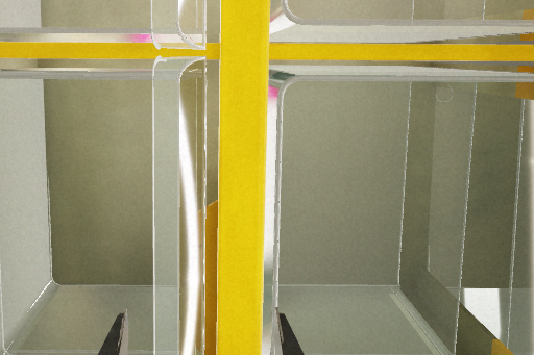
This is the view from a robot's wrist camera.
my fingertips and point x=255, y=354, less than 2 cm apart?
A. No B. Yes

A. No

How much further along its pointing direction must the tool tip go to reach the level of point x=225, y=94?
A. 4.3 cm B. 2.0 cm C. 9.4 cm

A. 4.3 cm

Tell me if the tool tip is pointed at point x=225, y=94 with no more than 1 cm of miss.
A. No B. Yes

A. No

